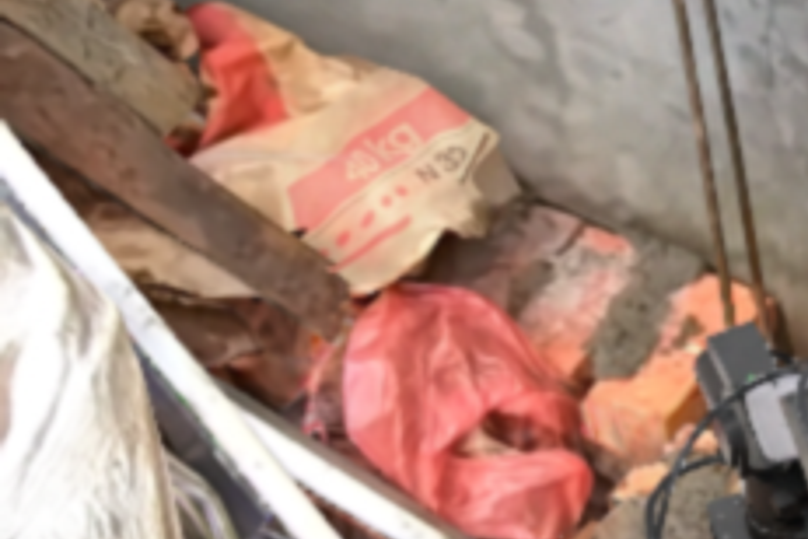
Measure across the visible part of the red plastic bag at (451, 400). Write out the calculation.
Physical span ≈ 23.5 cm
Edges: (362, 311), (574, 524)
Apparent span = √((574 - 362)² + (524 - 311)²) = 301 px
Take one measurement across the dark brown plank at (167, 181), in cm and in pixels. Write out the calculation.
Physical span ≈ 6.1 cm
Edges: (142, 219), (184, 157)
Apparent span = √((184 - 142)² + (219 - 157)²) = 75 px
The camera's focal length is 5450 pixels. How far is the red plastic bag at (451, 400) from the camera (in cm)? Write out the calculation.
Depth = focal length × physical span / apparent span = 5450 × 23.5 / 301 = 425.5 cm
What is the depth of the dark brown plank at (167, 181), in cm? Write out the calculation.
Depth = focal length × physical span / apparent span = 5450 × 6.1 / 75 = 443.3 cm
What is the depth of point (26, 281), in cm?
395.4
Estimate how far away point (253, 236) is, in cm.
425.4
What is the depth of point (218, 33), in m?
4.36
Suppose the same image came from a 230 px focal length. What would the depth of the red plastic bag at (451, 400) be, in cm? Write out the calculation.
Depth = focal length × physical span / apparent span = 230 × 23.5 / 301 = 18.0 cm
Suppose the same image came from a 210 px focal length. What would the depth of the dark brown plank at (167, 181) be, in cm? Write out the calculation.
Depth = focal length × physical span / apparent span = 210 × 6.1 / 75 = 17.1 cm
